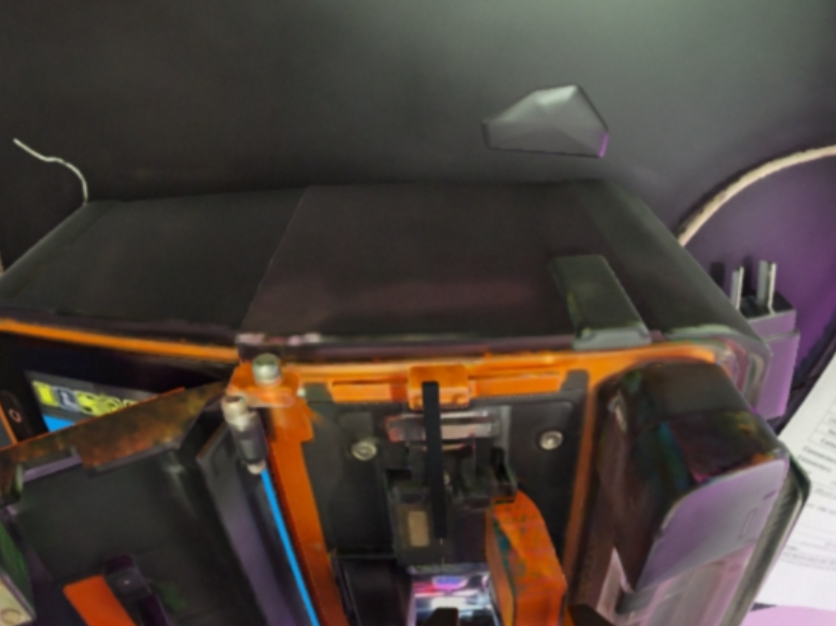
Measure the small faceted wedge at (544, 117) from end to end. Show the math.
Physical size ≈ 3.5 cm
Endpoints: (492, 113), (603, 122)
Size in pixels = √((603 − 492)² + (122 − 113)²) = 111 px
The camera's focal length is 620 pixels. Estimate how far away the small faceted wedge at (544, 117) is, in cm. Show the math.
Depth = focal length × physical size / size in pixels = 620 × 3.5 / 111 = 19.5 cm
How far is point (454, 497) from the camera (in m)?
0.113
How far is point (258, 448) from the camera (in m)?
0.106
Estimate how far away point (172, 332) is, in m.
0.114
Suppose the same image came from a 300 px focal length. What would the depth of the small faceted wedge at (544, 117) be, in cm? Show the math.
Depth = focal length × physical size / size in pixels = 300 × 3.5 / 111 = 9.5 cm
